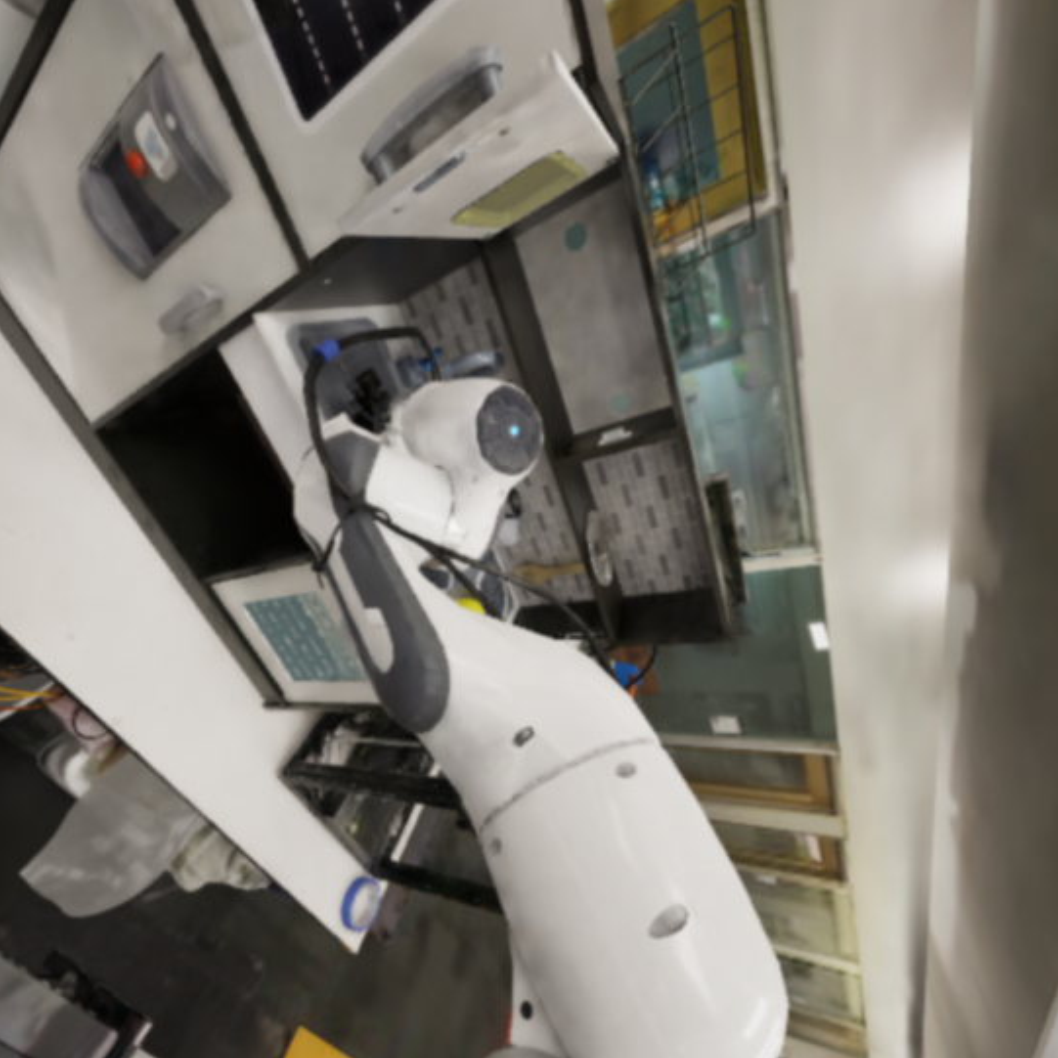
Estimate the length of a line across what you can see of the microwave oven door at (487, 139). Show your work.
True span ≈ 15.7 cm
Endpoints: (340, 228), (577, 86)
Apparent span = √((577 − 340)² + (228 − 86)²) = 276 px
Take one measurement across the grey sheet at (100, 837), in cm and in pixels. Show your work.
True span ≈ 20.2 cm
Endpoints: (70, 810), (151, 883)
Apparent span = √((151 − 70)² + (883 − 810)²) = 109 px
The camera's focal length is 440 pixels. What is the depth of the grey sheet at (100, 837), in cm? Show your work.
Depth = focal length × true span ÷ apparent span = 440 × 20.2 ÷ 109 = 81.5 cm
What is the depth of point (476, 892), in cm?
95.2
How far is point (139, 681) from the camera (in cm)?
75.8
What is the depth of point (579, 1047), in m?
0.162
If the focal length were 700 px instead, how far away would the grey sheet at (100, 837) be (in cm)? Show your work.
Depth = focal length × true span ÷ apparent span = 700 × 20.2 ÷ 109 = 129.7 cm
